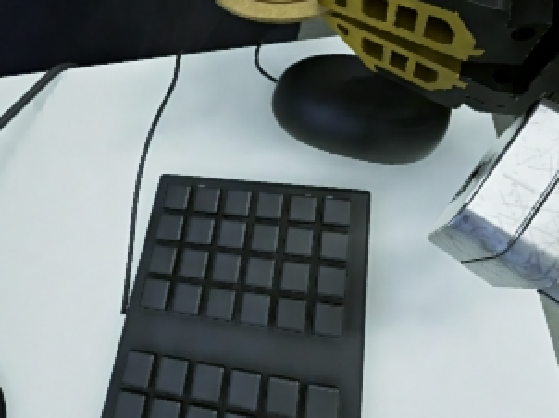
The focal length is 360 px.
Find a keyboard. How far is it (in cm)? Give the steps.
Position in the image: (239, 300)
Edge pixels: (104, 404), (360, 416)
Span in the image = √((360 - 104)² + (416 - 404)²) = 256 px
True span ≈ 13.4 cm
Depth = focal length × true span / span in the image = 360 × 13.4 / 256 = 18.8 cm
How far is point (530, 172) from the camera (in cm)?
8.2
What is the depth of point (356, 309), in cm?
18.9
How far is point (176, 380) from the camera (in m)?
0.186
